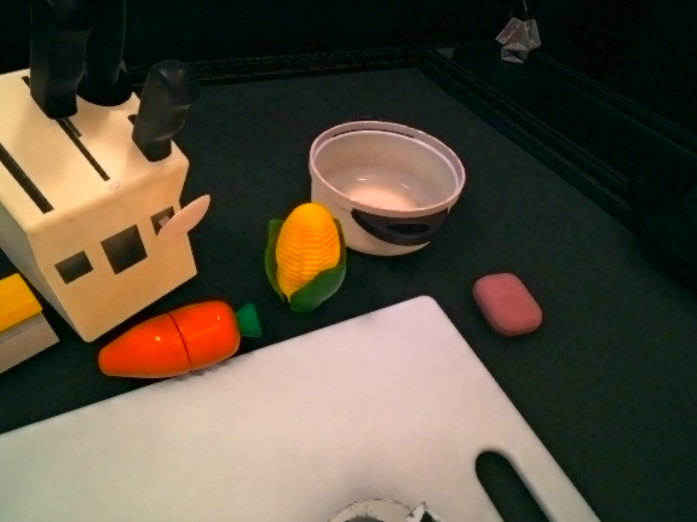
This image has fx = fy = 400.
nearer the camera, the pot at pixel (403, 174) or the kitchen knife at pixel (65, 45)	kitchen knife
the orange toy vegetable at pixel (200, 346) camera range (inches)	8
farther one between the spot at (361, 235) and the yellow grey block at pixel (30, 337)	spot at (361, 235)
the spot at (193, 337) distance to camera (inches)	8
